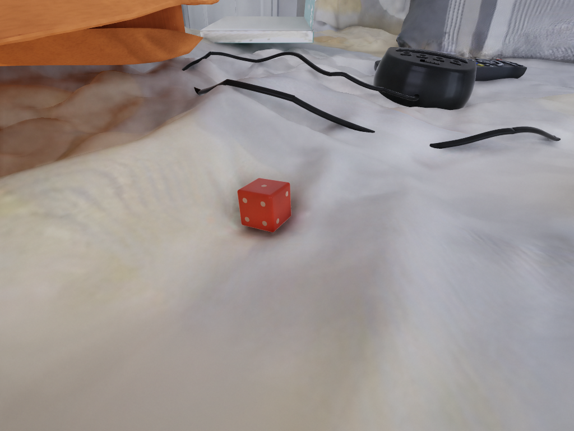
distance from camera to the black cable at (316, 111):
19.1 cm.
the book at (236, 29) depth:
44.7 cm.
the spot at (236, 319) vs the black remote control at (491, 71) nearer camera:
The spot at (236, 319).
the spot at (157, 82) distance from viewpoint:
23.6 cm.
